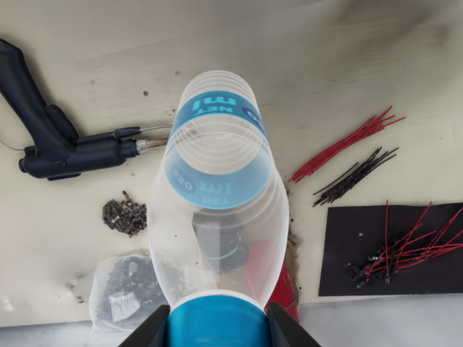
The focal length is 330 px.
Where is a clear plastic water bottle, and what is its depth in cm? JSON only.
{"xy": [232, 229], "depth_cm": 11.1}
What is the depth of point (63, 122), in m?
0.32
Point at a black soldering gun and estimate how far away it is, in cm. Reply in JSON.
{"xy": [54, 155], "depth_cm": 33.5}
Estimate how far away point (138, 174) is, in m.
0.37
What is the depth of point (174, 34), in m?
0.30
